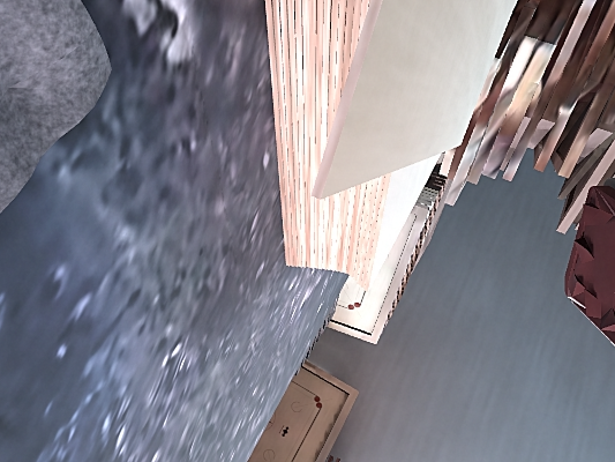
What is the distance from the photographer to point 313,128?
33.9 cm

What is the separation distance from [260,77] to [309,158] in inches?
3.09

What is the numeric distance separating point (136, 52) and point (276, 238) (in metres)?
0.26

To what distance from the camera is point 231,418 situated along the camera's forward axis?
54.2cm

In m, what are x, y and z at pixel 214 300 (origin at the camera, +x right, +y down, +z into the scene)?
(-0.064, 0.048, 0.372)

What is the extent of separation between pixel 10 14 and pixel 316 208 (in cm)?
28.8

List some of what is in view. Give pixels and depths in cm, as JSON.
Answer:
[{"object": "pale top panel", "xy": [385, 107], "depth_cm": 21.2}, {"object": "plywood sheet", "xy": [392, 216], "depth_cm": 43.4}]

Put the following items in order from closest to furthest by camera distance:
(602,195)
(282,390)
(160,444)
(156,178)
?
(602,195)
(156,178)
(160,444)
(282,390)

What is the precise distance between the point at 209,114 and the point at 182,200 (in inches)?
1.78

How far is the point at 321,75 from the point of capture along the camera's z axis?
0.991ft

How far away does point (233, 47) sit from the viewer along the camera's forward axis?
0.861ft

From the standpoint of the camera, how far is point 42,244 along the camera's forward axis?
19.5 cm

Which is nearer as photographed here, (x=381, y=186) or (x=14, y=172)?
(x=14, y=172)

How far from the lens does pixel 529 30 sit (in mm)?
1653

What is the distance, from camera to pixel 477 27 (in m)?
0.39

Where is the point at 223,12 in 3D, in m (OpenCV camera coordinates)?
(-0.038, -0.098, 0.242)

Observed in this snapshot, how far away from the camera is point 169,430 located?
0.39 meters

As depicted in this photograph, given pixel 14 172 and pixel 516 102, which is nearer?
pixel 14 172
